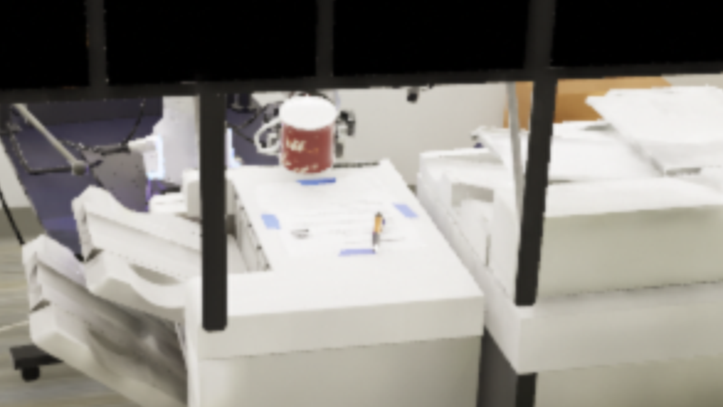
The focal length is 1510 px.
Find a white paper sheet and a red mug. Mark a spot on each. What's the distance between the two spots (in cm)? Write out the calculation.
White paper sheet: at (307, 218), depth ~ 232.0 cm
Red mug: at (297, 156), depth ~ 240.2 cm
Difference in the image plane ~ 10.7 cm
Depth difference = 240.2 - 232.0 = 8.2 cm
Straight-line distance = sqrt(difference in the image plane**2 + depth difference**2) = sqrt(10.7**2 + 8.2**2) = 13.5 cm
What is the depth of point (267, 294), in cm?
207.7
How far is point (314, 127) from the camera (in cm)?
236.2
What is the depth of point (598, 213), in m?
2.041
